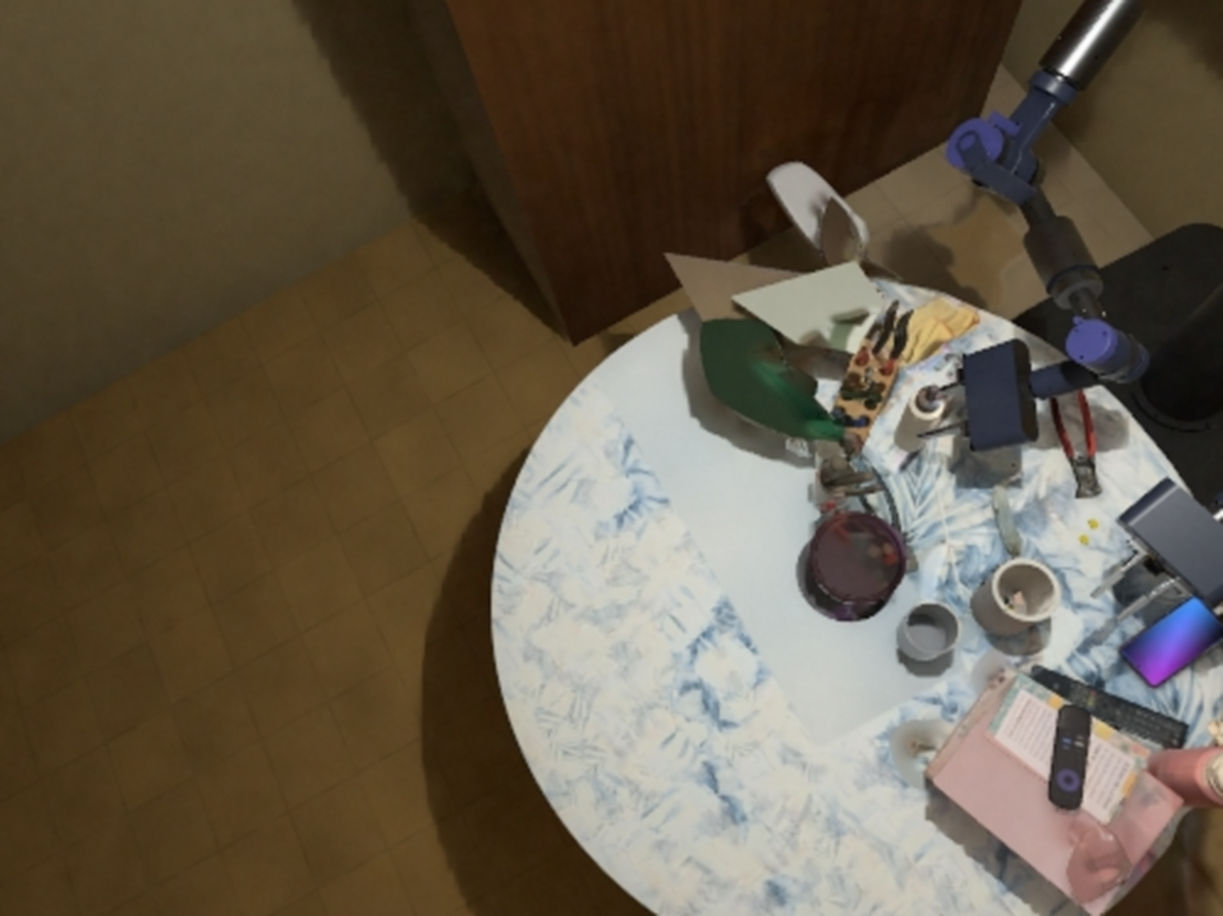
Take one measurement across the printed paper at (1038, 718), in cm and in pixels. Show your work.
Physical size ≈ 11.3 cm
Edges: (1014, 759), (1054, 692)
Size in pixels = sqrt((1054 - 1014)^2 + (759 - 692)^2) = 78 px
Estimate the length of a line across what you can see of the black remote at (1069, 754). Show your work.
Physical size ≈ 14.1 cm
Edges: (1063, 807), (1076, 704)
Size in pixels = sqrt((1076 - 1063)^2 + (807 - 704)^2) = 104 px
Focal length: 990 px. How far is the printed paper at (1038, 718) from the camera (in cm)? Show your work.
Distance = focal length * physical size / size in pixels = 990 * 11.3 / 78 = 143.4 cm
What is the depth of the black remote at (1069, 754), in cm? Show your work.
Distance = focal length * physical size / size in pixels = 990 * 14.1 / 104 = 134.2 cm
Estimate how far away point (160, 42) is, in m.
2.06
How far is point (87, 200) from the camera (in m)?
2.31
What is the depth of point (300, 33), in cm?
219.6
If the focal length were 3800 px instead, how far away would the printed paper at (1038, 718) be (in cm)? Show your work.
Distance = focal length * physical size / size in pixels = 3800 * 11.3 / 78 = 550.5 cm
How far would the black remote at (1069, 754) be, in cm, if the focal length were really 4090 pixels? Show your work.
Distance = focal length * physical size / size in pixels = 4090 * 14.1 / 104 = 554.5 cm
